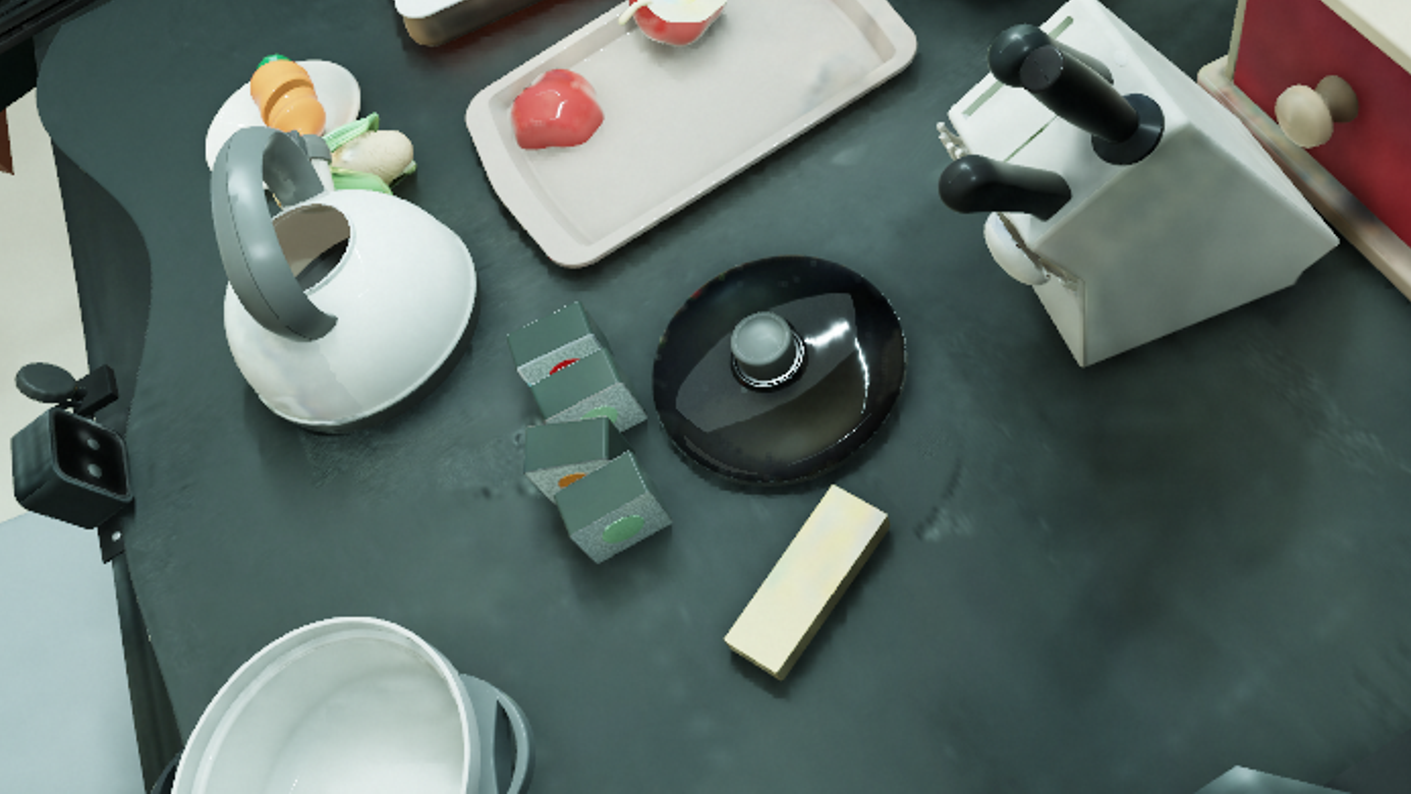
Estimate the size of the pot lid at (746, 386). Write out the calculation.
True size ≈ 11.2 cm
Endpoints: (664, 428), (895, 312)
Size in the image = √((895 - 664)² + (428 - 312)²) = 258 px
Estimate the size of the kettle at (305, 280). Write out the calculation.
True size ≈ 12.8 cm
Endpoints: (213, 215), (445, 379)
Size in the image = √((445 - 213)² + (379 - 215)²) = 284 px
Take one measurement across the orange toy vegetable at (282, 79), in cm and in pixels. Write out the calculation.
True size ≈ 3.5 cm
Endpoints: (253, 101), (301, 66)
Size in the image = √((301 - 253)² + (101 - 66)²) = 59 px
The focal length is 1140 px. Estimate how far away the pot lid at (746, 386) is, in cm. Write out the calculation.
Depth = focal length · true size / size in the image = 1140 · 11.2 / 258 = 49.5 cm
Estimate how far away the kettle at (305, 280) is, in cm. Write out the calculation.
Depth = focal length · true size / size in the image = 1140 · 12.8 / 284 = 51.4 cm
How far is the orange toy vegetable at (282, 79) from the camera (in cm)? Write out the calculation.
Depth = focal length · true size / size in the image = 1140 · 3.5 / 59 = 67.6 cm
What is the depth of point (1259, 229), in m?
0.415
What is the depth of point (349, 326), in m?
0.511
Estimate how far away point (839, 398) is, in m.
0.473
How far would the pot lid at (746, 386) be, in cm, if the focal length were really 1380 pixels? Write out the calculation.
Depth = focal length · true size / size in the image = 1380 · 11.2 / 258 = 59.9 cm
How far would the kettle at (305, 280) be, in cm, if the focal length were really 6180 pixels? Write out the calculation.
Depth = focal length · true size / size in the image = 6180 · 12.8 / 284 = 278.5 cm
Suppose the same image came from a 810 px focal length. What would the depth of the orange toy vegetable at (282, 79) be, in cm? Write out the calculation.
Depth = focal length · true size / size in the image = 810 · 3.5 / 59 = 48.1 cm
